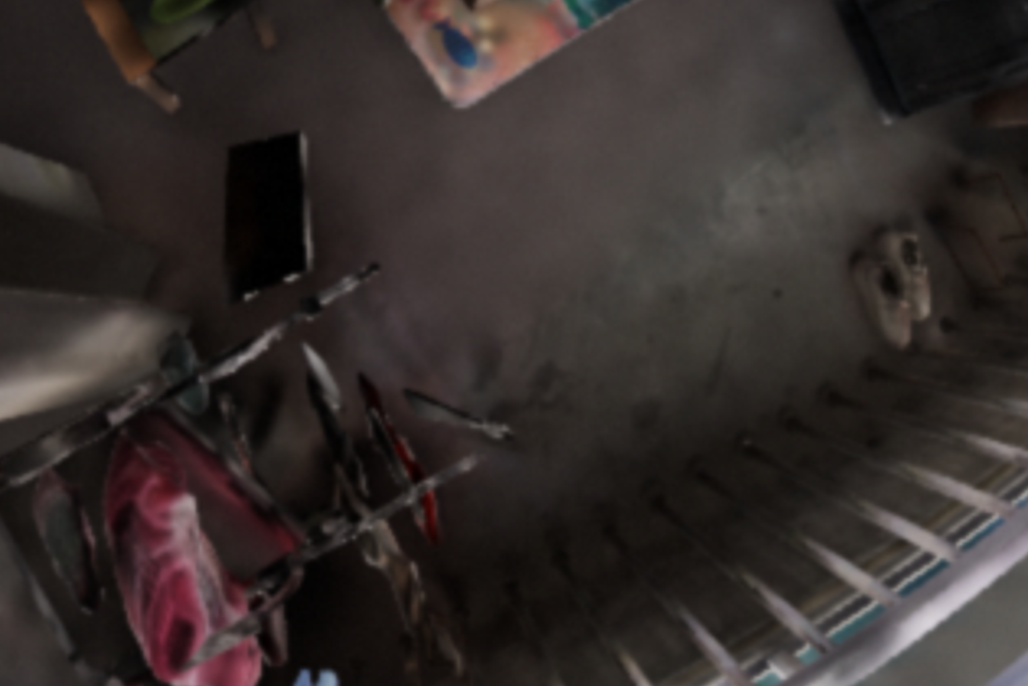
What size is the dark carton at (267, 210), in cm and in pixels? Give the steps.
Actual size: about 34.4 cm
Opposite edges: (267, 137), (267, 290)
Size in the image = 290 - 137 = 153 px
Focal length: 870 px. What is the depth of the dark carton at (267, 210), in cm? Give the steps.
Distance from the camera = focal length * actual size / size in the image = 870 * 34.4 / 153 = 195.6 cm
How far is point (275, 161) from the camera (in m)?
1.865
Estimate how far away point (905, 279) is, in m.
2.229
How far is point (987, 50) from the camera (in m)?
1.718
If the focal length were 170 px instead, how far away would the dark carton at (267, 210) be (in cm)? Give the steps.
Distance from the camera = focal length * actual size / size in the image = 170 * 34.4 / 153 = 38.2 cm
